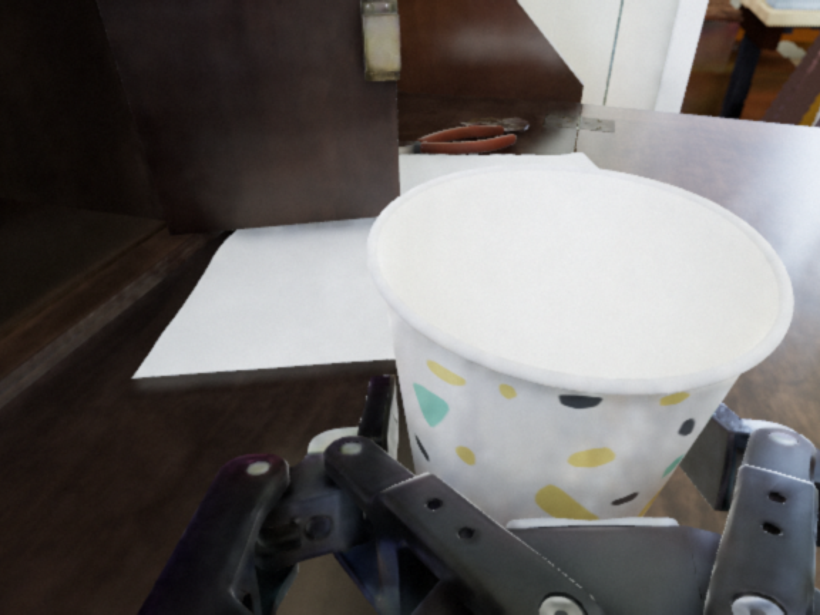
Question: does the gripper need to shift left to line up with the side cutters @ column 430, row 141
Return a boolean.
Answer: true

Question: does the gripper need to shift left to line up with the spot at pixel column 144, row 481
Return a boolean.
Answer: true

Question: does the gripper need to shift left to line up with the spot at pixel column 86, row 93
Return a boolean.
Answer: true

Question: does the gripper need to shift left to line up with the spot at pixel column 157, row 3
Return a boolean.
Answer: true

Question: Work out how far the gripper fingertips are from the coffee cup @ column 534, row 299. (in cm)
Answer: 2.8cm

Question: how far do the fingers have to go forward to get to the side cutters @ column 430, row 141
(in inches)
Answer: 14.3in

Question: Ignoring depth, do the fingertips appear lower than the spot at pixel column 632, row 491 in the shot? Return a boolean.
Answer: false

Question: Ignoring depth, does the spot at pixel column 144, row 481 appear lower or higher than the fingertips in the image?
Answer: lower

